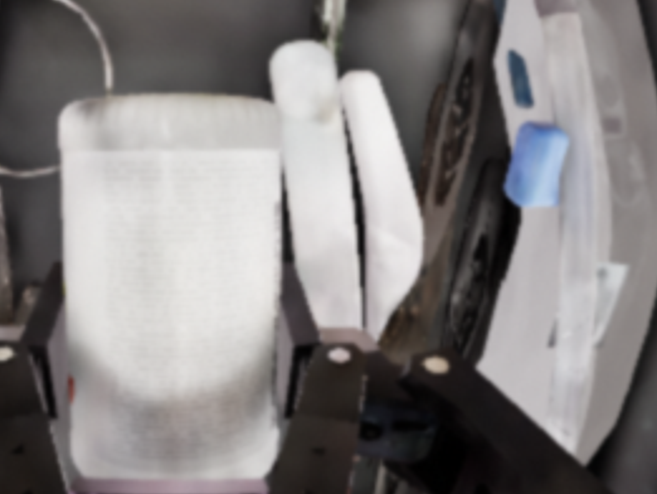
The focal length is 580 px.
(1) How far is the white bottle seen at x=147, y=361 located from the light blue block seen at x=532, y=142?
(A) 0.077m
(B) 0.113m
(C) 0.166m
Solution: B
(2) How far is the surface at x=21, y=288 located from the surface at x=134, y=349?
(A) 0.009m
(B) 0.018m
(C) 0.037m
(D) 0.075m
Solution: D
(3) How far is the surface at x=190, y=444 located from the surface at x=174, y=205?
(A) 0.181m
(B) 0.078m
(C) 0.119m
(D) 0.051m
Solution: D
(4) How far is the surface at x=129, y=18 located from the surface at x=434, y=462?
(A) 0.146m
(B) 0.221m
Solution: A
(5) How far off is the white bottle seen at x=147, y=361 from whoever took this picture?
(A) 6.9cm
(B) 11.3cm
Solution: B
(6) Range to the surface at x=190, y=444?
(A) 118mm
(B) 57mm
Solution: A
